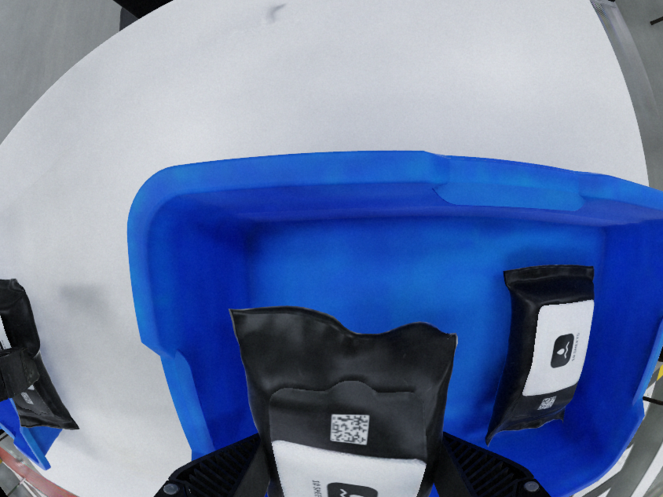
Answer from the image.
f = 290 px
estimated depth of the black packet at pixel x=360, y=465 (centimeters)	8.3
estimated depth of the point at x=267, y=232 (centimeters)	17.3
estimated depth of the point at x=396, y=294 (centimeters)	17.4
